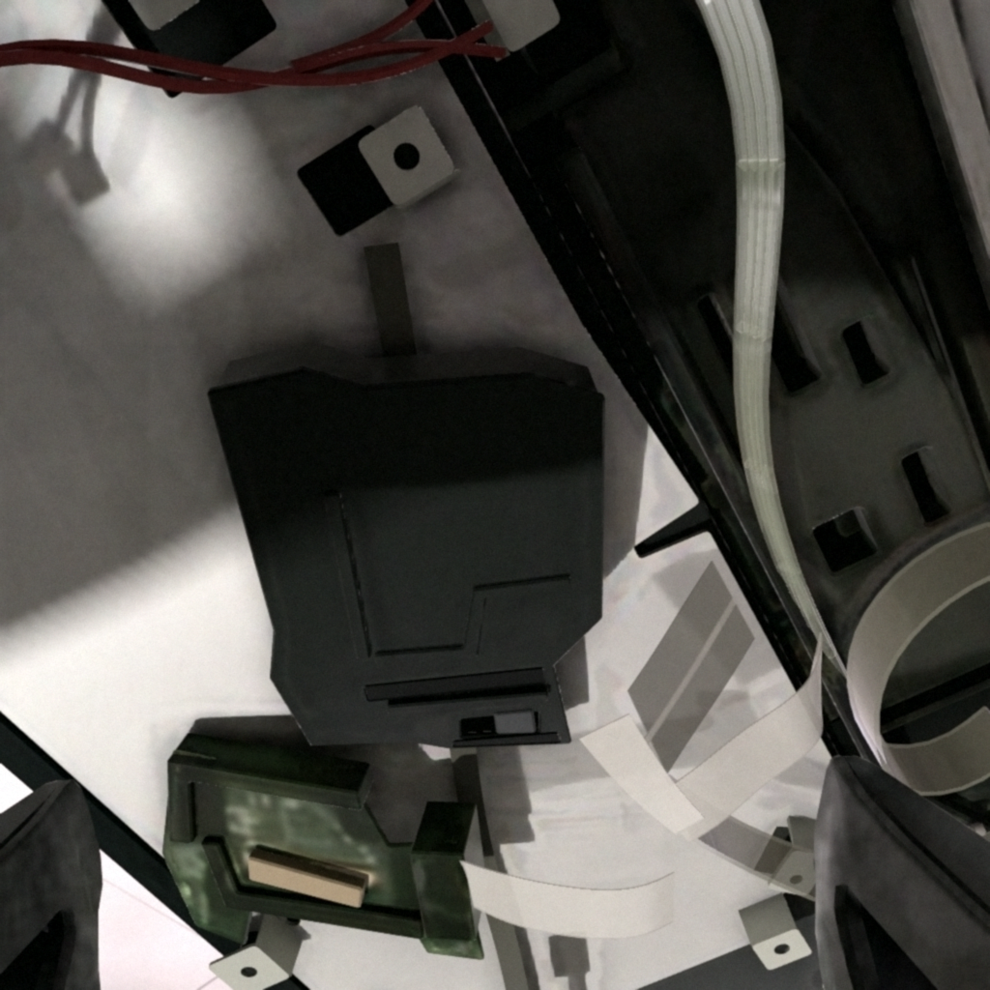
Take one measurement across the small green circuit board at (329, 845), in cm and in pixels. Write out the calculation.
True span ≈ 6.2 cm
Opposite edges: (163, 835), (483, 856)
Apparent span = √((483 − 163)² + (856 − 835)²) = 321 px
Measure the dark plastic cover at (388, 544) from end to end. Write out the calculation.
True span ≈ 5.4 cm
Opposite edges: (248, 543), (603, 547)
Apparent span = √((603 − 248)² + (547 − 543)²) = 355 px
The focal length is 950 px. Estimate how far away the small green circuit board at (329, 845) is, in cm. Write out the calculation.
Distance from the camera = focal length × true span ÷ apparent span = 950 × 6.2 ÷ 321 = 18.3 cm
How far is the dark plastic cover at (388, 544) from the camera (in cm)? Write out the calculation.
Distance from the camera = focal length × true span ÷ apparent span = 950 × 5.4 ÷ 355 = 14.5 cm
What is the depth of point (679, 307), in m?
0.146
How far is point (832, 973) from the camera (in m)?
0.092
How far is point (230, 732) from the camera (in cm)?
18.4
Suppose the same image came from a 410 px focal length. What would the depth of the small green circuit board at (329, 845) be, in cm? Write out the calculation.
Distance from the camera = focal length × true span ÷ apparent span = 410 × 6.2 ÷ 321 = 7.9 cm
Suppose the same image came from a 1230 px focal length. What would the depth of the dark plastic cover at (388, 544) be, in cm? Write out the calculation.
Distance from the camera = focal length × true span ÷ apparent span = 1230 × 5.4 ÷ 355 = 18.7 cm
